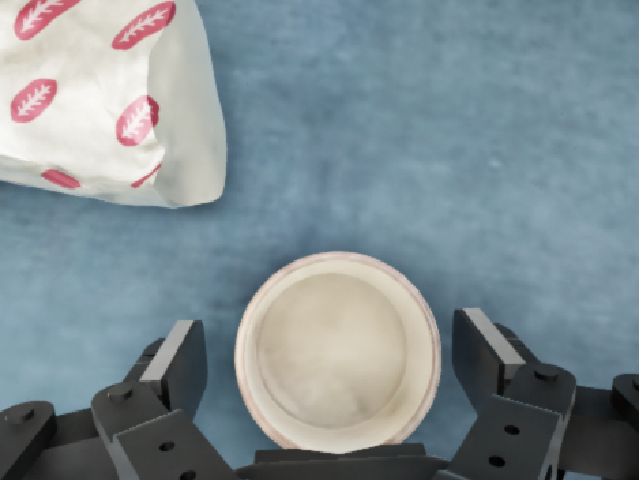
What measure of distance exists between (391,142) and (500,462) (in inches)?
5.19

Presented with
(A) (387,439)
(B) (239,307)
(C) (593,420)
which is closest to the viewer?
(C) (593,420)

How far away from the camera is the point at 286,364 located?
167 mm

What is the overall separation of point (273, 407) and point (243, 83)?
0.119m

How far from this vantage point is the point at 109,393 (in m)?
0.106

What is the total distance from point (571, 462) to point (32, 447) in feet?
0.359

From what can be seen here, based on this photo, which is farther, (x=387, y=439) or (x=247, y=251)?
(x=247, y=251)

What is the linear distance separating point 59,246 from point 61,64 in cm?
6.7

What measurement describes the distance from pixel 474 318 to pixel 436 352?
1.6cm

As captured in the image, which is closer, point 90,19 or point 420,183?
point 90,19

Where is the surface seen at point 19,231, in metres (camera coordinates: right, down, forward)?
(-0.108, -0.003, 0.178)

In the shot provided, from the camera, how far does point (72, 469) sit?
102mm

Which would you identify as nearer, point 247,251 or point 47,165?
point 47,165

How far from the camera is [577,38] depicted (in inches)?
7.76

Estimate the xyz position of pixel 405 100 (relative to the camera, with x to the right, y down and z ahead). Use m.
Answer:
(0.033, -0.054, 0.190)

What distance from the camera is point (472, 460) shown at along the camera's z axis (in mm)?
76

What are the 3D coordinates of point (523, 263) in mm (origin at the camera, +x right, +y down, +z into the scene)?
(75, 9, 181)

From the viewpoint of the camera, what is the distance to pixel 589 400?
0.351 ft

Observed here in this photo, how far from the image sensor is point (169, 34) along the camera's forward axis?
0.457ft

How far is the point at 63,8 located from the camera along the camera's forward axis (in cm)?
14.4

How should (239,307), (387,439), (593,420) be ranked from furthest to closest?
(239,307) → (387,439) → (593,420)

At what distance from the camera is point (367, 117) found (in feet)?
0.619

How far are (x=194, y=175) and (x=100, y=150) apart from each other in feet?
0.090
